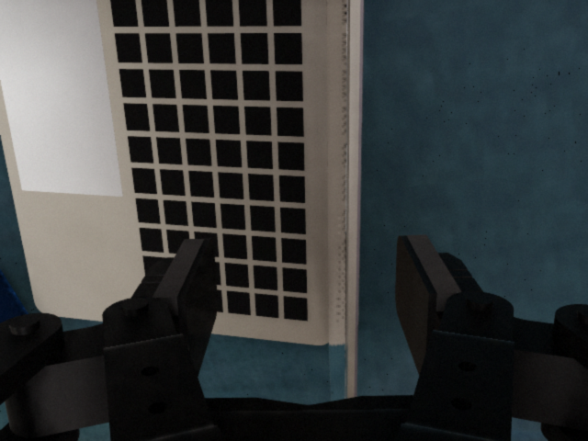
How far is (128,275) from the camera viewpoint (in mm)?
396

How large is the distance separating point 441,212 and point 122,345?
276 millimetres

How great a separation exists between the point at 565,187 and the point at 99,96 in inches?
10.45

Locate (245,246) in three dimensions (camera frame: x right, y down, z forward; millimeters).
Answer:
(-29, 16, 367)

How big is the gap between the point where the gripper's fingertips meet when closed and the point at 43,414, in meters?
0.07

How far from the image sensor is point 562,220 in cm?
33.1

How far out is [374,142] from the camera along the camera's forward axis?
1.110 feet

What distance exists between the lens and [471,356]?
0.09m

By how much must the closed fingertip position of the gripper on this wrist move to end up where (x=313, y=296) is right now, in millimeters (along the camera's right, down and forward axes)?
(9, 31, 213)

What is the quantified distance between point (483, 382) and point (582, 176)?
27.5cm

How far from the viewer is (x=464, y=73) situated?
31.5cm

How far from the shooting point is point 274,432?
8.1cm

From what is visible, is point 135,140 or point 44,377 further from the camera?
point 135,140

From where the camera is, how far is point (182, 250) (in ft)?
0.48

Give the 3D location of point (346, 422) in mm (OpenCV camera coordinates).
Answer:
(7, 28, 83)

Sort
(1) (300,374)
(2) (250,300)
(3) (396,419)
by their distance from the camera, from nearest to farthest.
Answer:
1. (3) (396,419)
2. (2) (250,300)
3. (1) (300,374)

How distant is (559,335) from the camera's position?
0.350 feet

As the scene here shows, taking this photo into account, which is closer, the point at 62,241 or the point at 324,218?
the point at 324,218

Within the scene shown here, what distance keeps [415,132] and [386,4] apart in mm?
69

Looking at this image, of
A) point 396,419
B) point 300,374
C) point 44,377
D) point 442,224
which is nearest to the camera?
point 396,419

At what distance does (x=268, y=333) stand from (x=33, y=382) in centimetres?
28.5

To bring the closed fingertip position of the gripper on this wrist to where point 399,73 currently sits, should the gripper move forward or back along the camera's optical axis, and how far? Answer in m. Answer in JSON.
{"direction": "forward", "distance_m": 0.167}

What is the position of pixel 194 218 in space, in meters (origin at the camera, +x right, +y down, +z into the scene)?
(-0.060, -0.001, 0.369)

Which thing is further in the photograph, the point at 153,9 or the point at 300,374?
the point at 300,374

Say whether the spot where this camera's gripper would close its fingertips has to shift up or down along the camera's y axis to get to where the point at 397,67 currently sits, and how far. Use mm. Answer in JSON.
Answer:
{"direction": "up", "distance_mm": 95}

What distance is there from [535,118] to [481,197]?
50 mm

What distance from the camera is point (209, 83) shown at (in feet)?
1.10
